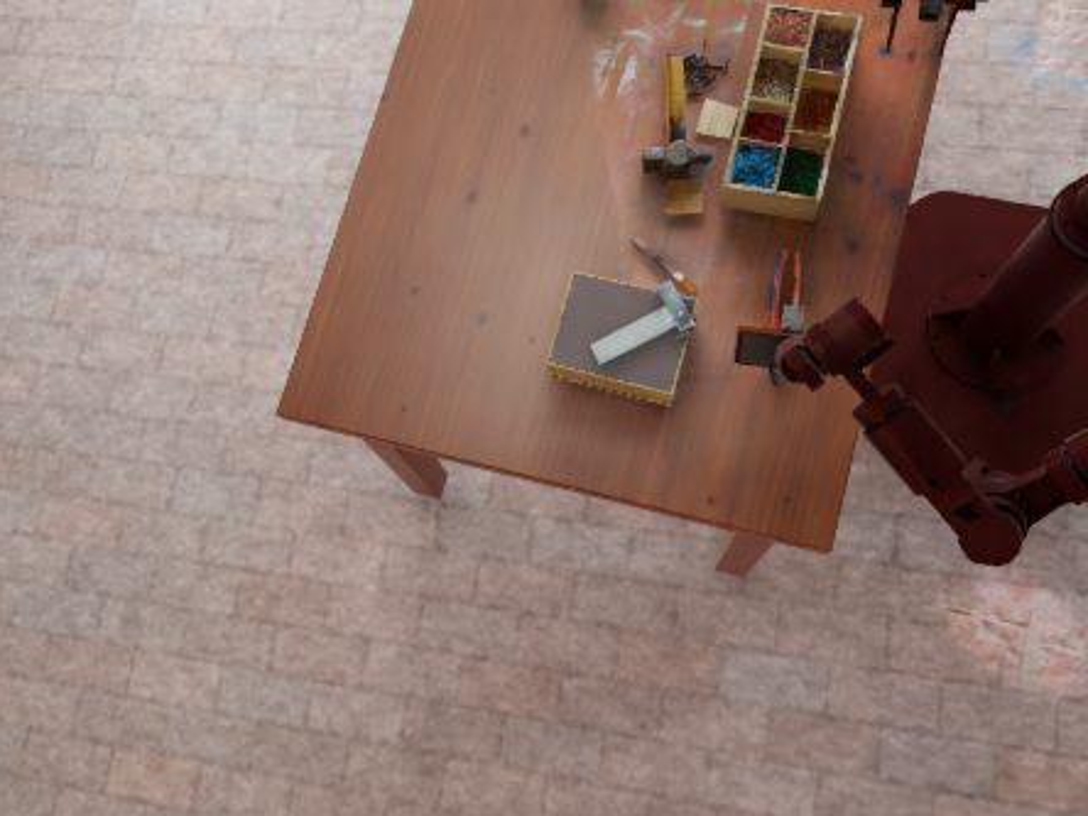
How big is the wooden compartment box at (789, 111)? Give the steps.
True size: about 32.3 cm
Edge pixels: (767, 213), (813, 9)
Size in the image = sqrt((813 - 767)^2 + (213 - 9)^2) = 209 px
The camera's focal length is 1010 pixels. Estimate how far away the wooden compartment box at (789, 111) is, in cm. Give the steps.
Distance from the camera = focal length * true size / size in the image = 1010 * 32.3 / 209 = 156.1 cm
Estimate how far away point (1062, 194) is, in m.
1.542
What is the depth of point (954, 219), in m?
2.051
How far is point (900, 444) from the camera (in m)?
1.128
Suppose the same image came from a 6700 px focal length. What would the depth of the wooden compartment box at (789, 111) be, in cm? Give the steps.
Distance from the camera = focal length * true size / size in the image = 6700 * 32.3 / 209 = 1035.5 cm
